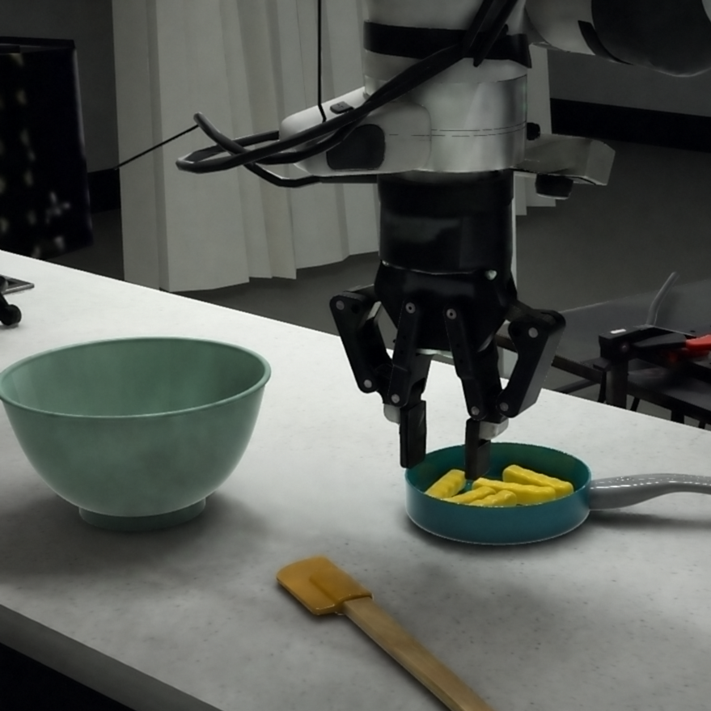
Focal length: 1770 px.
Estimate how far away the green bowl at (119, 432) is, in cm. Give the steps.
Actual size ~ 13.9 cm
Opposite edges: (14, 433), (252, 433)
Apparent size = 252 - 14 = 238 px
Distance from the camera = focal length * actual size / apparent size = 1770 * 13.9 / 238 = 103.4 cm
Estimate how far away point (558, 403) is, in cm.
129.5
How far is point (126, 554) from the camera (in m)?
1.04
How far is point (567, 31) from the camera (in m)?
0.94
